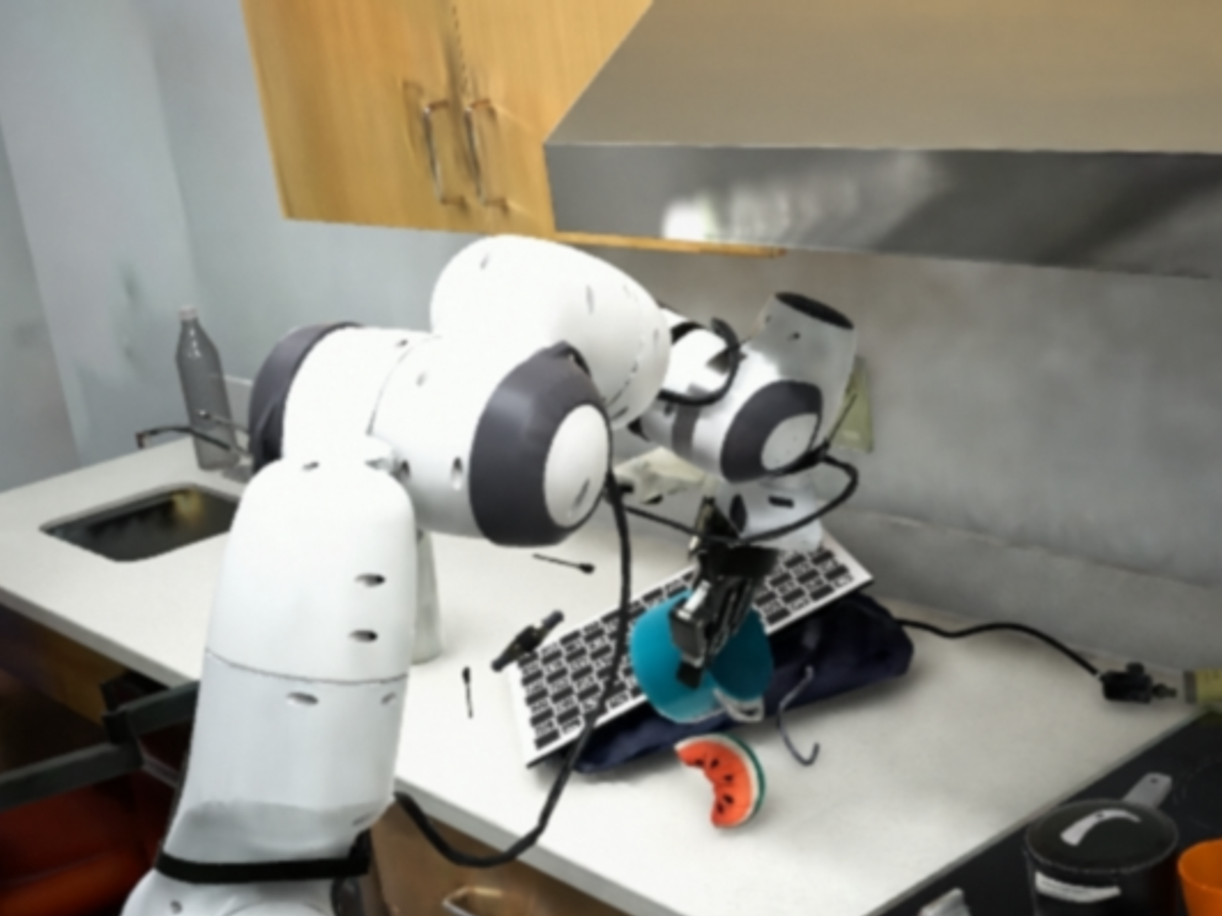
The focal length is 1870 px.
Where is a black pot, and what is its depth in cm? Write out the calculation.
Position in the image: (1096, 905)
Endpoints: (1033, 899), (1175, 903)
Size in pixels = sqrt((1175 - 1033)^2 + (903 - 899)^2) = 142 px
True size ≈ 10.5 cm
Depth = focal length * true size / size in pixels = 1870 * 10.5 / 142 = 138.3 cm
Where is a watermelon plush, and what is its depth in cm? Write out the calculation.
Position in the image: (737, 790)
Endpoints: (706, 734), (749, 821)
Size in pixels = sqrt((749 - 706)^2 + (821 - 734)^2) = 97 px
True size ≈ 8.7 cm
Depth = focal length * true size / size in pixels = 1870 * 8.7 / 97 = 167.7 cm
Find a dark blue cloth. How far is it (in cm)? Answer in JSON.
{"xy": [799, 670], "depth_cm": 188.2}
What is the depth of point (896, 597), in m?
2.174
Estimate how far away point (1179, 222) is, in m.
1.046
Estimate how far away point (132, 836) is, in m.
2.662
